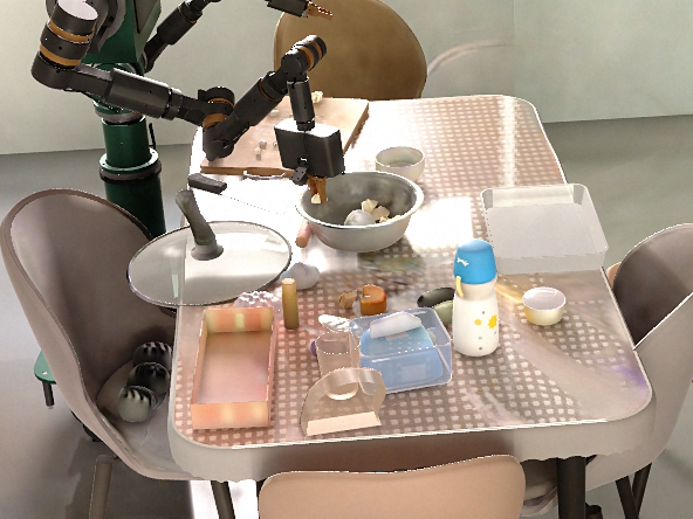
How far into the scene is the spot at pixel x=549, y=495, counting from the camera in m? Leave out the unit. 2.84
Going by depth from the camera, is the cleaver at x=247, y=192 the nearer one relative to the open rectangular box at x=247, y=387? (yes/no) No.
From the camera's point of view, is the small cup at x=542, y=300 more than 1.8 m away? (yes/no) Yes.
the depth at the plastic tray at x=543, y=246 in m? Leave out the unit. 3.02
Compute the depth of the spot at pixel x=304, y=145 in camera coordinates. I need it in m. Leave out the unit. 2.96
